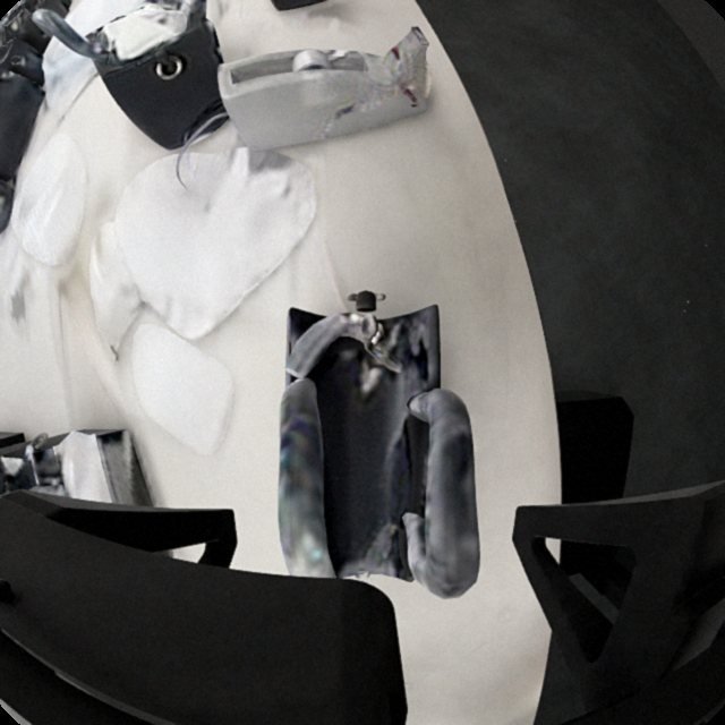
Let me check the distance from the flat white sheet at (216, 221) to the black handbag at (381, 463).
28.1 centimetres
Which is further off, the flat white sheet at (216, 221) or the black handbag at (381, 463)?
the flat white sheet
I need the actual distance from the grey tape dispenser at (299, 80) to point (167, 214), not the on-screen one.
19.8 centimetres
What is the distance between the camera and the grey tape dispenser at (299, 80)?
23.6 centimetres
